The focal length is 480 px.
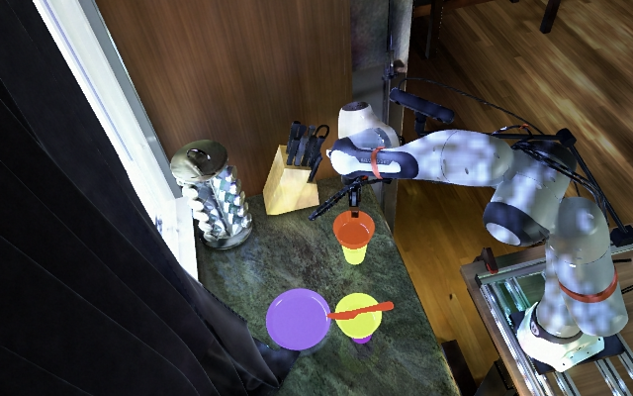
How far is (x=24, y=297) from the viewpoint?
0.406 meters

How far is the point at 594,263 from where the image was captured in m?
0.932

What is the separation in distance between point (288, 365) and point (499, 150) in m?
0.796

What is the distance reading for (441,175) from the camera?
978mm

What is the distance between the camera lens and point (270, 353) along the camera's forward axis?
1.329 m

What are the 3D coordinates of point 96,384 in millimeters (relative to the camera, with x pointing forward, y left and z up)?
(538, 245, -208)

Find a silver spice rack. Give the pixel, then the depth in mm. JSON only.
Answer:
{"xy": [190, 160], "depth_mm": 1349}

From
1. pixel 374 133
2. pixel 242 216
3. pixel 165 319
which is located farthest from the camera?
pixel 242 216

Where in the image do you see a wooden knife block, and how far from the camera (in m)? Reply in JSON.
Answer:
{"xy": [286, 195], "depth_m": 1.562}

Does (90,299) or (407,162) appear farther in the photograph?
(407,162)

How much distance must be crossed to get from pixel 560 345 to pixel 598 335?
0.239 meters

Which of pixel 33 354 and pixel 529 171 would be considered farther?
pixel 529 171

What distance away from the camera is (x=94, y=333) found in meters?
0.506

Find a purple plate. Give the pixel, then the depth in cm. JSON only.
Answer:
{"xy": [294, 322], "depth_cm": 138.2}

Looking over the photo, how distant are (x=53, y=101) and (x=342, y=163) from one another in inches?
26.51

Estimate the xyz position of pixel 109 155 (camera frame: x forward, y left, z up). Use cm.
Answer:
(69.3, 29.7, 6.0)

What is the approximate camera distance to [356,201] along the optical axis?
1328mm

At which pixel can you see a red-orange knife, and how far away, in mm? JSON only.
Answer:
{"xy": [345, 317], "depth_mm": 1235}

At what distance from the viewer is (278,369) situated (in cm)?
129.1

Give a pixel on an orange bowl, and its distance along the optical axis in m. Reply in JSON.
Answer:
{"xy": [351, 233], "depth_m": 1.419}

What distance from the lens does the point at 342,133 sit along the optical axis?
1.229m

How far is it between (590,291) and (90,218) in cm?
94.8
